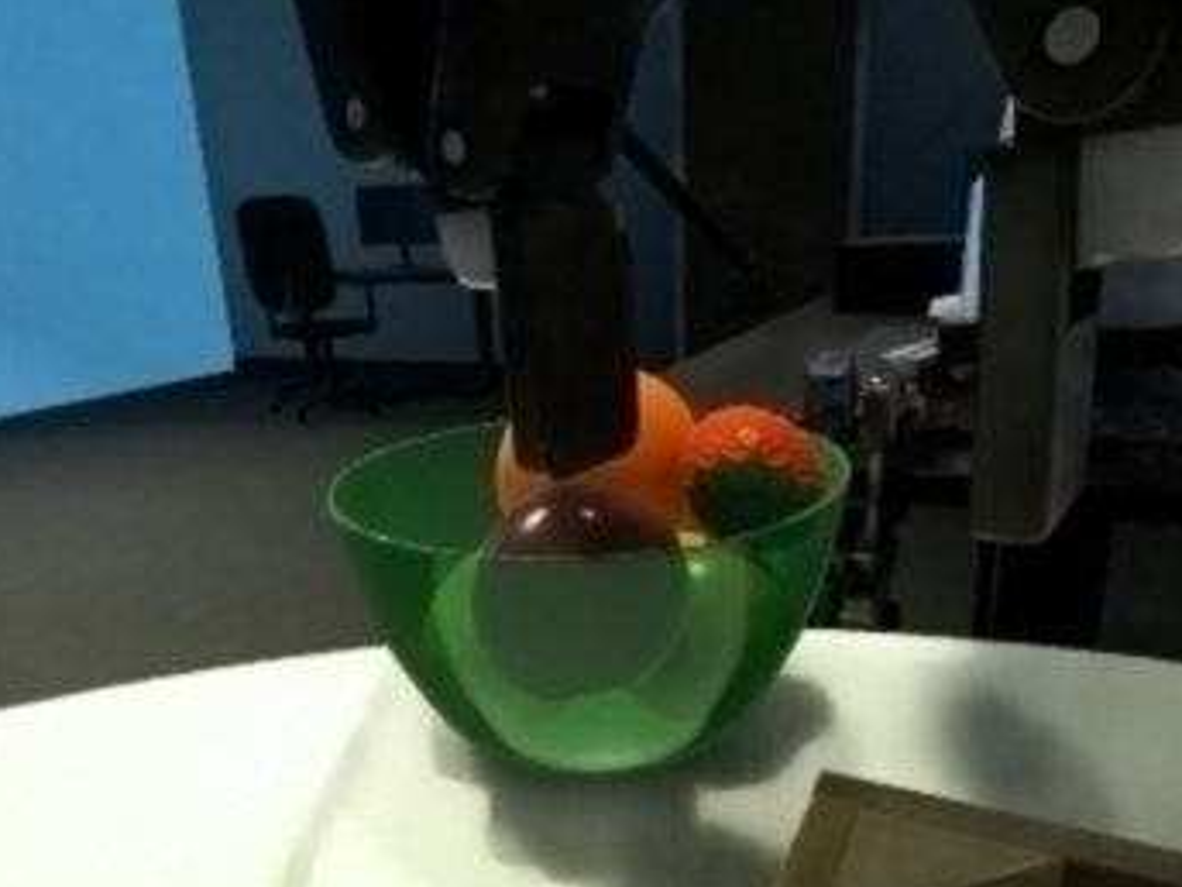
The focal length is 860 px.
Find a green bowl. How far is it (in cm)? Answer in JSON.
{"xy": [578, 706], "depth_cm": 20.7}
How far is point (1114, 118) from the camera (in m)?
0.071
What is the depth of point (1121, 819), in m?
0.223
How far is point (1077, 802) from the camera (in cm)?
23.0
